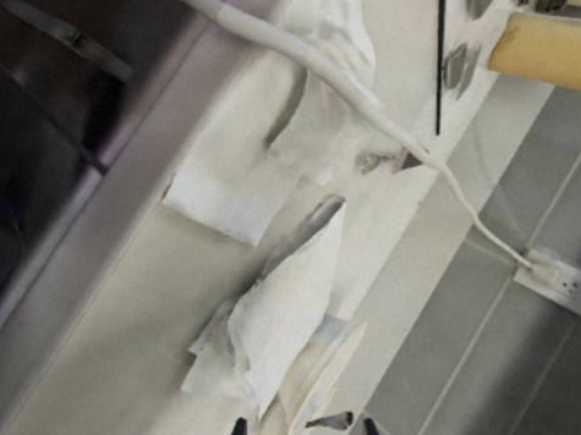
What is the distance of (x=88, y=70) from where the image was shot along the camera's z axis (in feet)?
0.626

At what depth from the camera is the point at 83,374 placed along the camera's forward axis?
141 millimetres

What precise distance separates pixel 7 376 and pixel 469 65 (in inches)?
17.69

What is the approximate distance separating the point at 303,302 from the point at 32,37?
333 millimetres

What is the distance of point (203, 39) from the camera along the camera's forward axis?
131mm

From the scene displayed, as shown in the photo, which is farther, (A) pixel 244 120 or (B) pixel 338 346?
(B) pixel 338 346

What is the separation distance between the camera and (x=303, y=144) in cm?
15.6

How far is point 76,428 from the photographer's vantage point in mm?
157

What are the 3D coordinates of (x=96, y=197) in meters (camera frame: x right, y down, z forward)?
(-0.089, -0.011, 0.137)

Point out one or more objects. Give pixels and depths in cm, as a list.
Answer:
- white paper towel (240, 342): 20.4 cm
- white board (478, 4): 23.8 cm
- white power cable (321, 65): 11.1 cm

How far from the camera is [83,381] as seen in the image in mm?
144

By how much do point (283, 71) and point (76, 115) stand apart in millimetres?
142

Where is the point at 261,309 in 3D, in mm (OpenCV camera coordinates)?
(-19, 60, 205)

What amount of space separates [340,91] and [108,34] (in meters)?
0.177

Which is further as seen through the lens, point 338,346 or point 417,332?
point 417,332

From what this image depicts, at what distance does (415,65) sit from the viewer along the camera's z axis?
0.785ft

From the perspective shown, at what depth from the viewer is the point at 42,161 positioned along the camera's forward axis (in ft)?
0.611

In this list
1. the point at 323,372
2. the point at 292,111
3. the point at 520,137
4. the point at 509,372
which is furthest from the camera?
the point at 520,137
